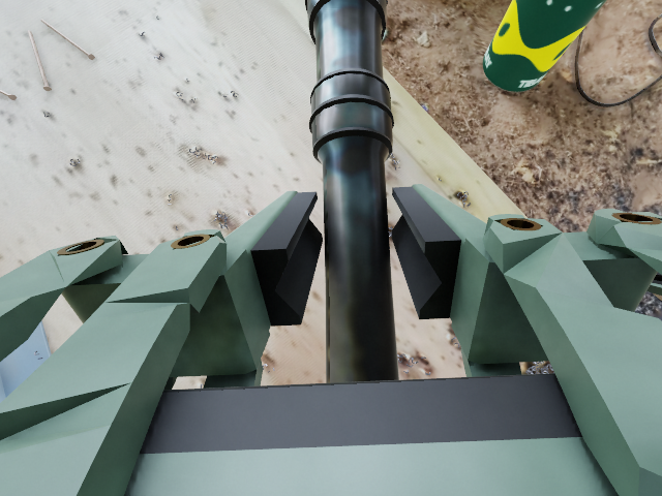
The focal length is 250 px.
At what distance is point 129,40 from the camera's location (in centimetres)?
21.8

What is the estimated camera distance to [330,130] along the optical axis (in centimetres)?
9.0

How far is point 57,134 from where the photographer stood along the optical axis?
20.7cm

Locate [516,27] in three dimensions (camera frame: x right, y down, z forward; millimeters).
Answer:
(418, -492, 506)

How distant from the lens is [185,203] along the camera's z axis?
0.182 meters

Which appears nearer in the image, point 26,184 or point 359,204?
point 359,204

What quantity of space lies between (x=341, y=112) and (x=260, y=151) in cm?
11.0

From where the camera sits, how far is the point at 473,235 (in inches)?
1.89

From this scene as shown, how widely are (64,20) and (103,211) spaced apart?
18.2 cm

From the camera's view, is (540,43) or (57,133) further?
(540,43)

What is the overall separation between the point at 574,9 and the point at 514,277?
760 millimetres

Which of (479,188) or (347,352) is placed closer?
(347,352)

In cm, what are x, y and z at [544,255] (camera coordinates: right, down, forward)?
(2.9, 0.1, 3.1)

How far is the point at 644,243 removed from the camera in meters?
0.032

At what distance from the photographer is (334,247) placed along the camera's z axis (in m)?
0.084

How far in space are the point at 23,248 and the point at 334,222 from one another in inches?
9.12

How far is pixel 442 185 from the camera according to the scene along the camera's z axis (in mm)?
160
